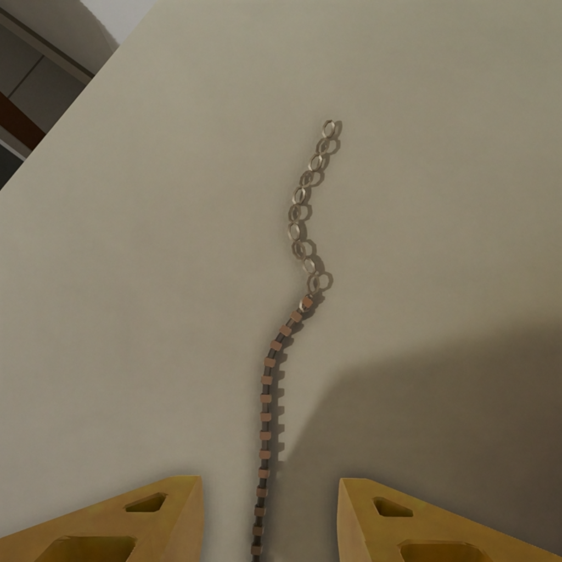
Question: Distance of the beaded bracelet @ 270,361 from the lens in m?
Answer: About 0.112 metres

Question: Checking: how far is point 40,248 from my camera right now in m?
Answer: About 0.115 metres

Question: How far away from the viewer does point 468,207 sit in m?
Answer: About 0.120 metres

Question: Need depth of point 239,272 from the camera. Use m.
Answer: About 0.116 metres

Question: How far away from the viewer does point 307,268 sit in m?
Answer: About 0.117 metres

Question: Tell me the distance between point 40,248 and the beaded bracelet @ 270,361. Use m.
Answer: About 0.058 metres

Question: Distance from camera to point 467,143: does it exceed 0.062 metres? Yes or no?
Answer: Yes

